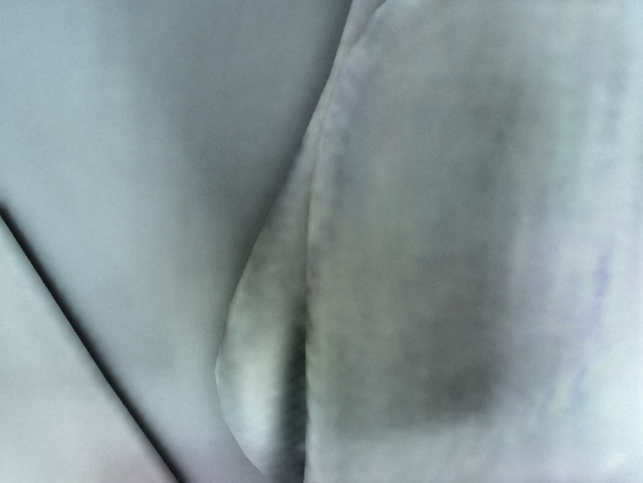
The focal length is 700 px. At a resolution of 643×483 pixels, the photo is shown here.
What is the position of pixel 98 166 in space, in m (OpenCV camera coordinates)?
(-0.034, -0.011, 0.106)

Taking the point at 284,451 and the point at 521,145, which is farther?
the point at 284,451

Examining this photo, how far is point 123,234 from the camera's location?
11.1cm

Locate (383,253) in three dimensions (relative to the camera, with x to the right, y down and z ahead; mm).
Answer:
(9, 2, 103)

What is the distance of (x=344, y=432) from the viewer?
11.2 cm

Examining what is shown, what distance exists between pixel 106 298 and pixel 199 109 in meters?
0.035

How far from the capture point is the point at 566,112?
0.317 ft

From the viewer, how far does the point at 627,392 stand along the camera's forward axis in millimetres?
118

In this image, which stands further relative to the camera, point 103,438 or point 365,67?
point 103,438

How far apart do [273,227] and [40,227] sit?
0.036 metres

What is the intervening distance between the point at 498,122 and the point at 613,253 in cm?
2.8

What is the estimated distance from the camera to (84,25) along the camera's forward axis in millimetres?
98

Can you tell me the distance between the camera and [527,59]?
0.094 metres

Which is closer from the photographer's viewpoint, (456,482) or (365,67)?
(365,67)

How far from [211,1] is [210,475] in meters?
0.084

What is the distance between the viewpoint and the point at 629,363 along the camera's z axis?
0.378ft

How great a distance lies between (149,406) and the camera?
124 mm

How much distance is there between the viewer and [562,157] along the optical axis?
0.326ft

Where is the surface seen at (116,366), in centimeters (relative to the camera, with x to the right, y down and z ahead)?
(-3.5, 2.1, 12.0)

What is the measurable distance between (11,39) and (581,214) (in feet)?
0.279
